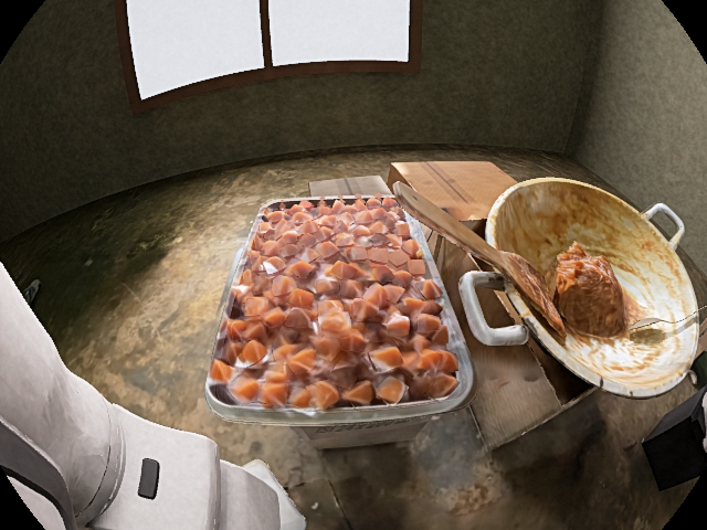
[request] Which is more close to camera, the point at x=365, y=239 or the point at x=250, y=154?
[reply] the point at x=365, y=239
[request] Which is more close to camera, the tray at x=470, y=382 or the wooden spatula at x=534, y=286?
[reply] the tray
[request] Which is more close to camera, the point at x=472, y=45 or the point at x=344, y=434?
[reply] the point at x=344, y=434
[request] Which is more close to camera, the point at x=378, y=103 or the point at x=619, y=215?
[reply] the point at x=619, y=215
[request] Camera distance of the point at x=248, y=331?
[reply] 26.6 cm
